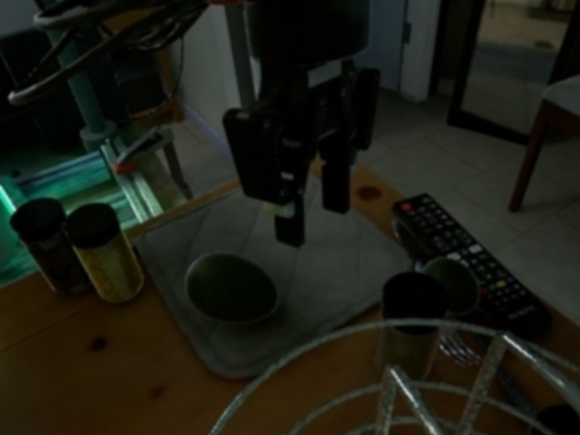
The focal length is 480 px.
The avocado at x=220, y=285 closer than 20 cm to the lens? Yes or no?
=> No.
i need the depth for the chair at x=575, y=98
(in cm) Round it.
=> 139 cm.
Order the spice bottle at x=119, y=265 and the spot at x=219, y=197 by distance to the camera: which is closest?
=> The spice bottle at x=119, y=265.
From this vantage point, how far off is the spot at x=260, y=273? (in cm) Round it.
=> 39 cm.
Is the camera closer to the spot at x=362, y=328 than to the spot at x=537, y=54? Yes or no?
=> Yes.
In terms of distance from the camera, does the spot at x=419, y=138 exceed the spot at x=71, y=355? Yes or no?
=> Yes.
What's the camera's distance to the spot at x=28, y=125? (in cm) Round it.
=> 90 cm.
